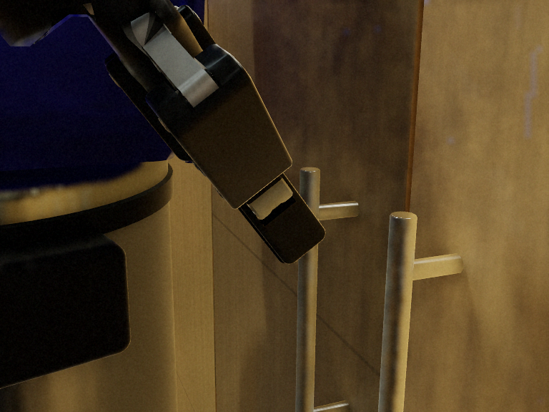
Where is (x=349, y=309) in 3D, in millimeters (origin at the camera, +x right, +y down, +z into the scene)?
(49, 67, 409)

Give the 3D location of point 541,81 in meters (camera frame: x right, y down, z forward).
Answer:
(0.102, -0.047, 0.239)

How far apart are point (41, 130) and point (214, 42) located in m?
0.207

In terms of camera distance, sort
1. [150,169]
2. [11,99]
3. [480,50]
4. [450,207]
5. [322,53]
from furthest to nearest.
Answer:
1. [150,169]
2. [322,53]
3. [11,99]
4. [450,207]
5. [480,50]

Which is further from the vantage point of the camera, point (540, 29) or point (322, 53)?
point (322, 53)

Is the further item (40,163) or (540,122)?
(40,163)

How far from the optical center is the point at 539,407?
256 mm

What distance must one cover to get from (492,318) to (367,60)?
6.36 inches

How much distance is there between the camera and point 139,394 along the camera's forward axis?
484 millimetres

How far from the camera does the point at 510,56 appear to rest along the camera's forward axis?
0.253m

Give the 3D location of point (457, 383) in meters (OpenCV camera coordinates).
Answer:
(0.089, 0.087, 0.307)

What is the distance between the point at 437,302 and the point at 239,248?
33.0 cm

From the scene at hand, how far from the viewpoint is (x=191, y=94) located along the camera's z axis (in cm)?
17.3

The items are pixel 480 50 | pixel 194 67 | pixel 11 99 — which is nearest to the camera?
pixel 194 67

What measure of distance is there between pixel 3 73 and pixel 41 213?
0.285 feet

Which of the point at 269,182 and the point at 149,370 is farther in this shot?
the point at 149,370

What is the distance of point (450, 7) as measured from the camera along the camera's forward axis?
28.5 cm

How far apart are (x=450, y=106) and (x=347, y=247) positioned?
5.42 inches

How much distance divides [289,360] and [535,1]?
36.0cm

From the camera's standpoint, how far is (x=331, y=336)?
0.439 meters

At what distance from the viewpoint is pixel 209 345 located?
0.777 m

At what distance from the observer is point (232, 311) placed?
66.6 centimetres

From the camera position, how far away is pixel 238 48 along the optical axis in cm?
56.8
